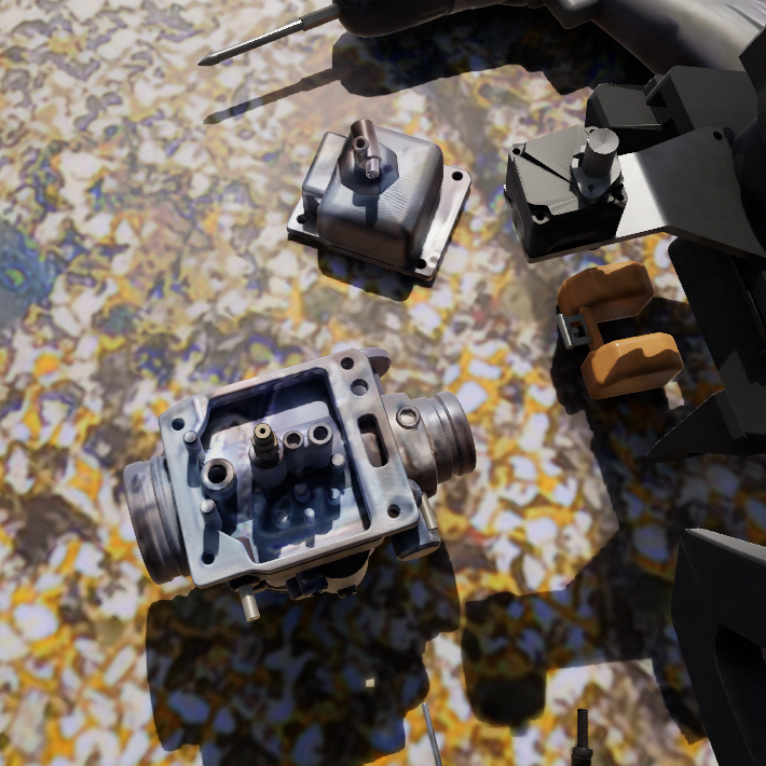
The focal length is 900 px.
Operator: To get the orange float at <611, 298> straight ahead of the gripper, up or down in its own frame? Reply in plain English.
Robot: It's down in the gripper's frame.
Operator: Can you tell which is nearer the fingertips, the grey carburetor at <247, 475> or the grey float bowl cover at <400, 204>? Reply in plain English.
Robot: Nearer: the grey carburetor
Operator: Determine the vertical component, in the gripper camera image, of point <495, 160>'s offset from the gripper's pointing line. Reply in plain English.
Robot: Nudge it 1.6cm up.
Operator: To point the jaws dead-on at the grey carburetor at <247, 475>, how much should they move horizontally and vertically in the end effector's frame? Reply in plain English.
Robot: You'd move 2.7cm left and 5.6cm down.
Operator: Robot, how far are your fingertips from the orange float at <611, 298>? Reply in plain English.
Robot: The gap is 26.2cm.
